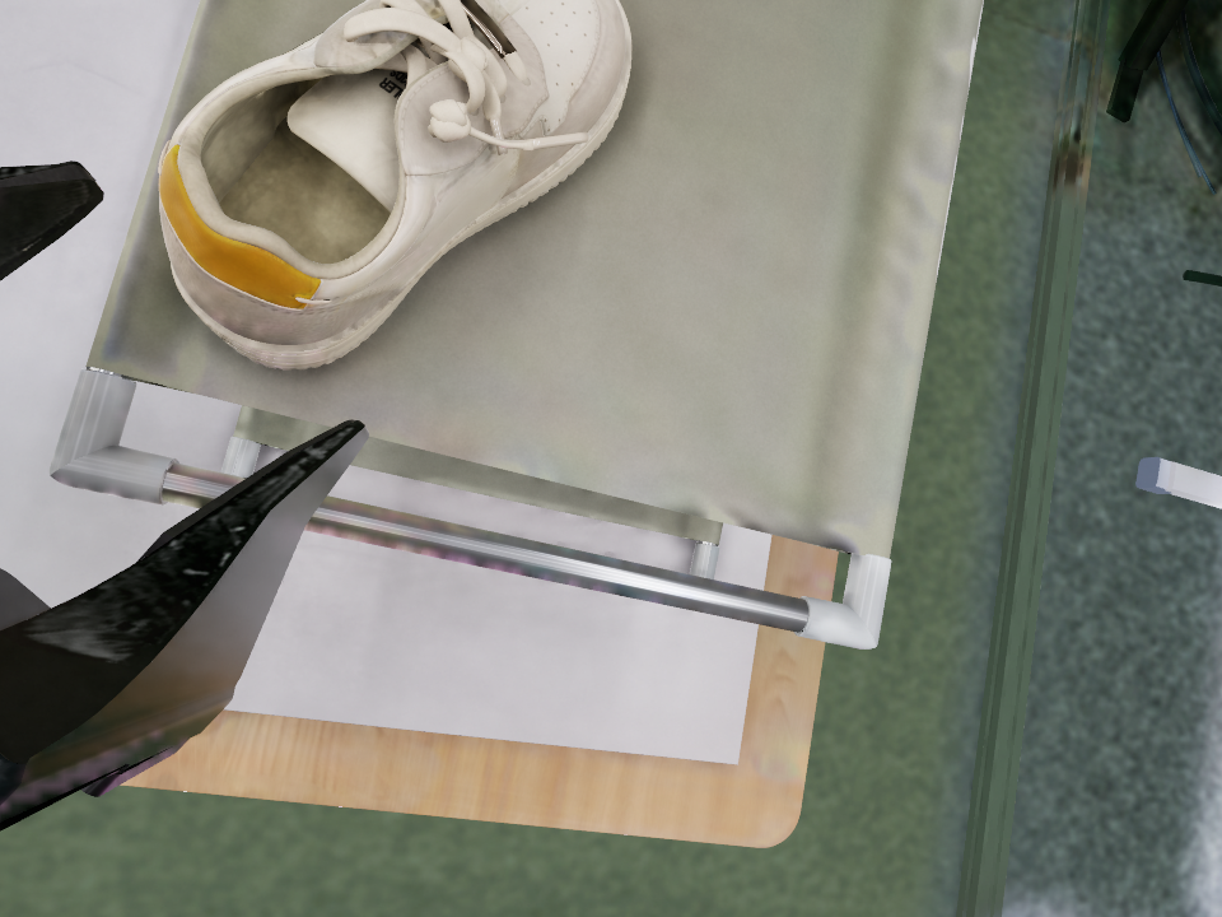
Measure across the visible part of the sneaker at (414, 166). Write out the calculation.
True span: about 6.7 cm
Edges: (311, 38), (470, 236)
Span in the image = sqrt((470 - 311)^2 + (236 - 38)^2) = 254 px
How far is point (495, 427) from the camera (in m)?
0.268
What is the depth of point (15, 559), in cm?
39.2
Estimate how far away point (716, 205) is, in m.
0.295
